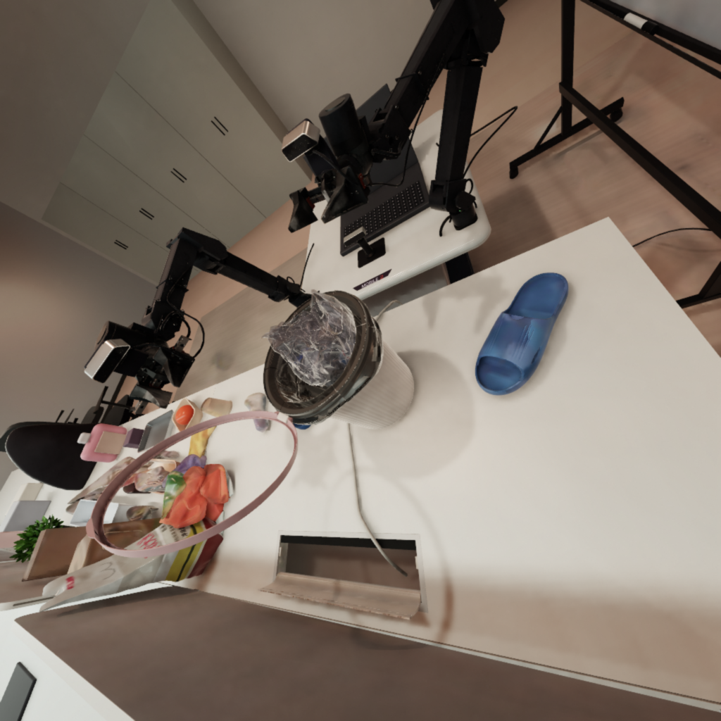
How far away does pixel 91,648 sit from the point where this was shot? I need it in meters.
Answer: 0.42
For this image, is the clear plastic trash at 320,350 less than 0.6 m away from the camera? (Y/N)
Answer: Y.
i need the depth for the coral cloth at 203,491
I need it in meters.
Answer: 0.81
